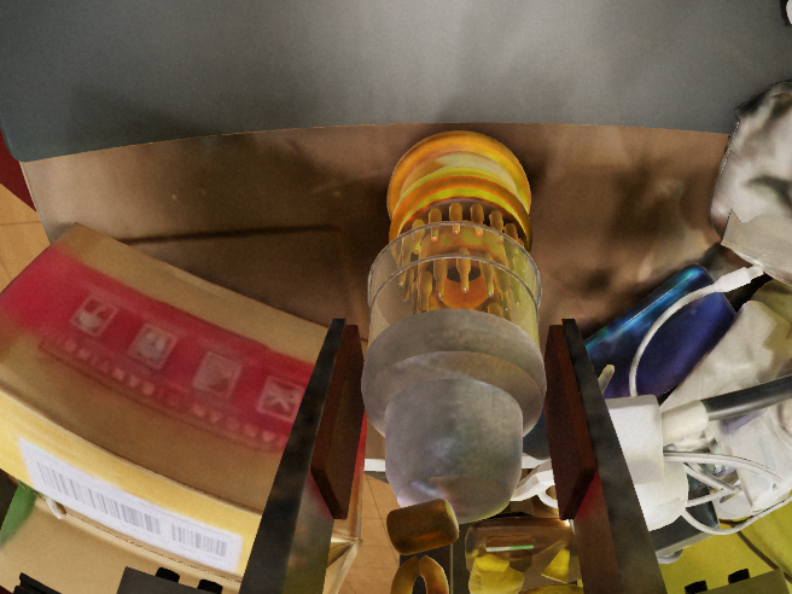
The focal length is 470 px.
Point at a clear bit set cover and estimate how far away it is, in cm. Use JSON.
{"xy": [454, 400], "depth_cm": 8.9}
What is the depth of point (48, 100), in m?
0.153
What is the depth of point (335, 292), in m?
0.218
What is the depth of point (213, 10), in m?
0.142
